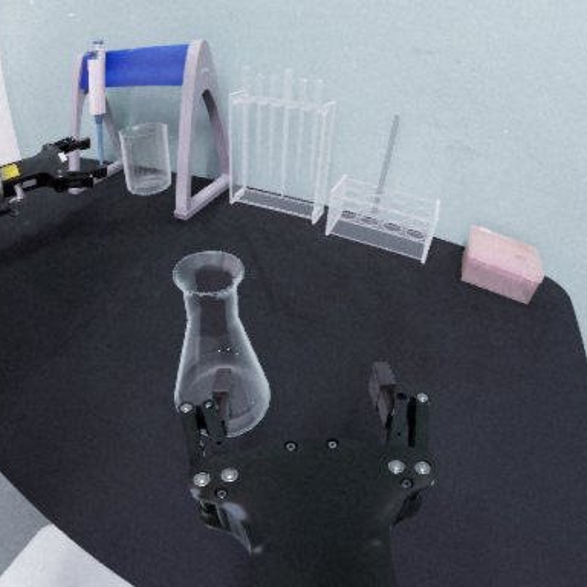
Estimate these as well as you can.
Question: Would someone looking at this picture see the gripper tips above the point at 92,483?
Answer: yes

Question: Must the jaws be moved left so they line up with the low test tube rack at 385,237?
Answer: no

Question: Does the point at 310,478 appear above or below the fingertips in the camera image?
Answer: below

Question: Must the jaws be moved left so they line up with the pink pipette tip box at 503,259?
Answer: no

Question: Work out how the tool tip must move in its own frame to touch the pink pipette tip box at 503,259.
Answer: right by 29.7 cm; down by 3.7 cm; forward by 26.4 cm

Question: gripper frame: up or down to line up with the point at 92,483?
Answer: down

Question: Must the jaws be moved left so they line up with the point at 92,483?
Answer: yes

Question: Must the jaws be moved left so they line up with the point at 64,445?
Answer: yes

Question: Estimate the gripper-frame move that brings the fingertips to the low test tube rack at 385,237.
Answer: right by 15.6 cm; down by 5.3 cm; forward by 37.9 cm

